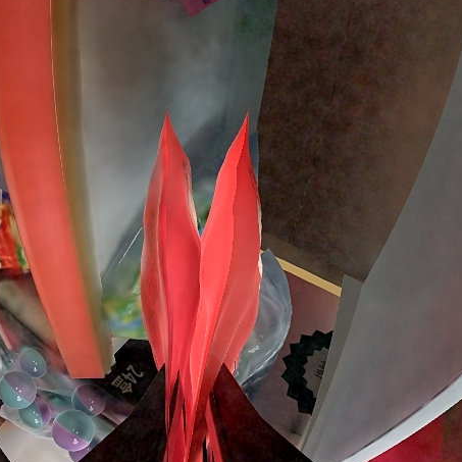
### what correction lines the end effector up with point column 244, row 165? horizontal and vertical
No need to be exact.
2 cm to the right, 5 cm up.

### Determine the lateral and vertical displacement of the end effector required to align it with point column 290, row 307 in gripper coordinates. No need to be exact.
11 cm to the right, 11 cm down.

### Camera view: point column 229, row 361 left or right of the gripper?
Right.

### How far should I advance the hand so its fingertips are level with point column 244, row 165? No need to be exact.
7 cm.

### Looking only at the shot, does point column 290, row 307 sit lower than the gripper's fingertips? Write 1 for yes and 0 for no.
0.

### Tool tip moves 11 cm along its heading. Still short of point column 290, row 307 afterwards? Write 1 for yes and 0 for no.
1

